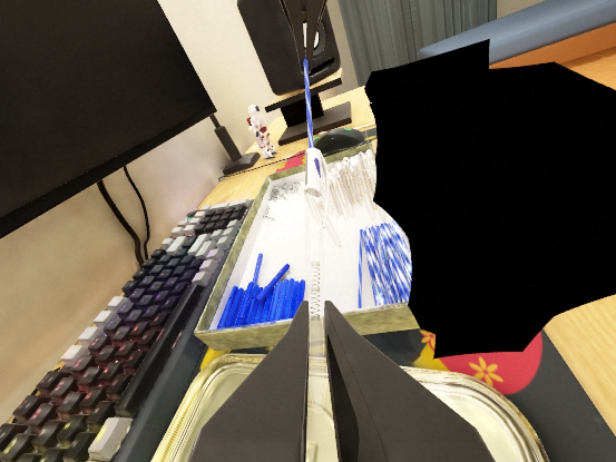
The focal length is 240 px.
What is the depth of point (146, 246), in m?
0.473
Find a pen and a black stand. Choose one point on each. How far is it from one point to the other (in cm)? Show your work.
Pen: at (314, 197), depth ~ 13.8 cm
Black stand: at (242, 161), depth ~ 67.5 cm
Difference in the image plane ~ 20.2 cm
Depth difference = 67.5 - 13.8 = 53.7 cm
Total distance = sqrt(difference in the image plane**2 + depth difference**2) = sqrt(20.2**2 + 53.7**2) = 57.4 cm
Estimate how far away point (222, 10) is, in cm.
100.3
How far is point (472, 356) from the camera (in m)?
0.157
